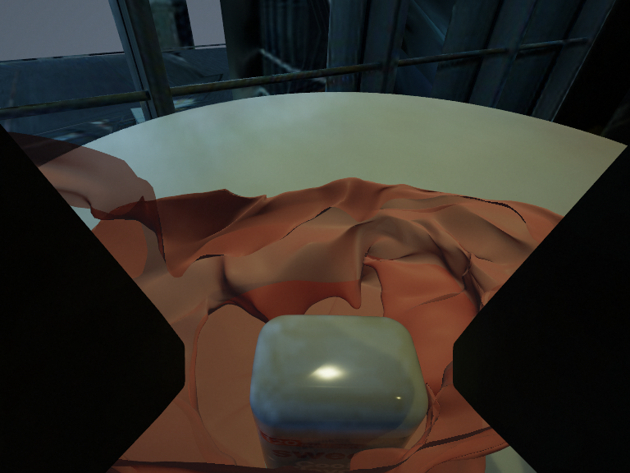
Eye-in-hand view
Input: Depth of pixel 186,163 from the viewer? Measure in centimeters.
Output: 42.0
Input: farther from camera: pixel 214,160 than pixel 161,390? (Y/N)
Output: Y.
Input: Check: pixel 250,168 nearer than 30 centimeters to camera? (Y/N)
Output: N.
Input: How far back from the lens is pixel 568,224? Measure in centimeters.
Output: 4.9
Input: Estimate the distance between the camera and pixel 571,286. Measure in centimeters.
Output: 4.9
